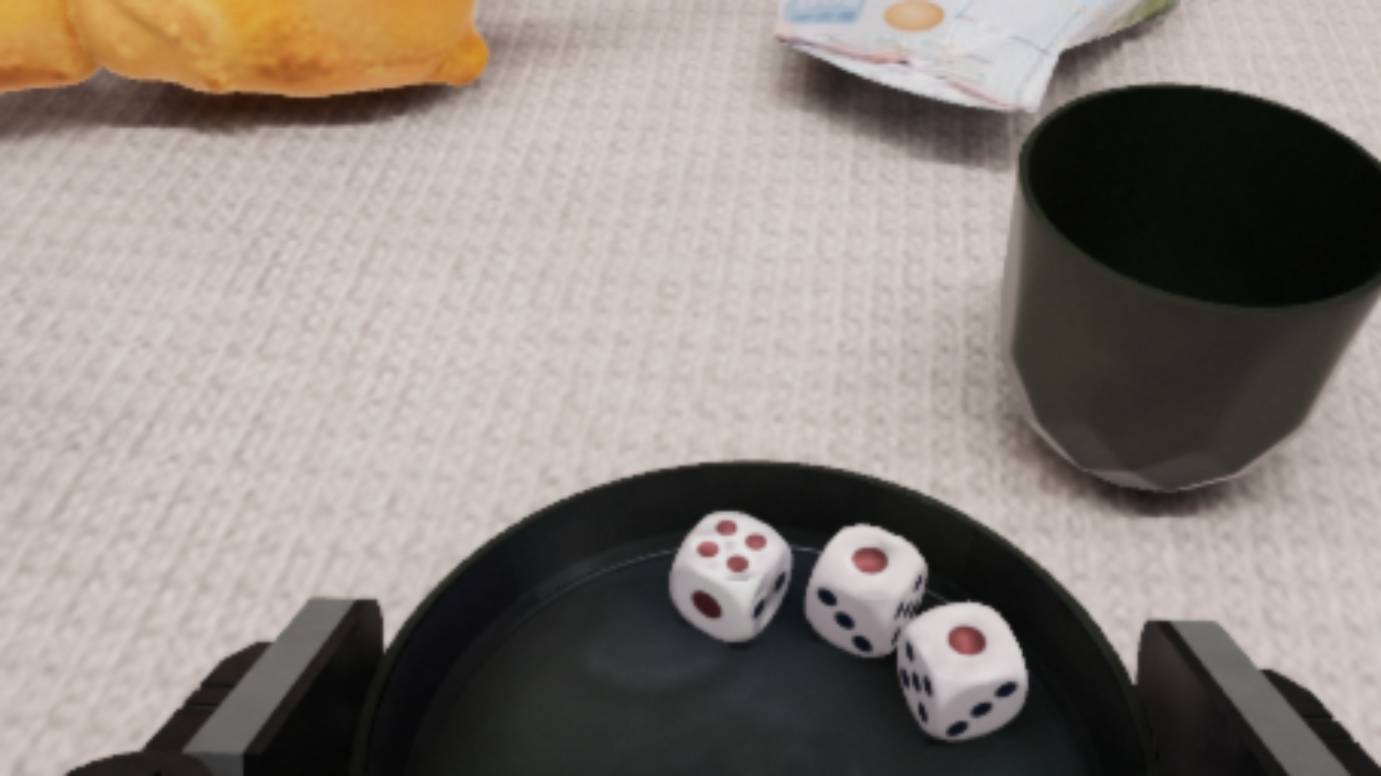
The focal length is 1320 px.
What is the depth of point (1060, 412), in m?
0.276
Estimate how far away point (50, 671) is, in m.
0.262
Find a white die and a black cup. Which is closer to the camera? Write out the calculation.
White die: at (710, 576), depth ≈ 15.2 cm
Black cup: at (1218, 296), depth ≈ 31.3 cm
Comparison: 15.2 < 31.3
Closer to the camera: white die
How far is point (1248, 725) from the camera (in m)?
0.115
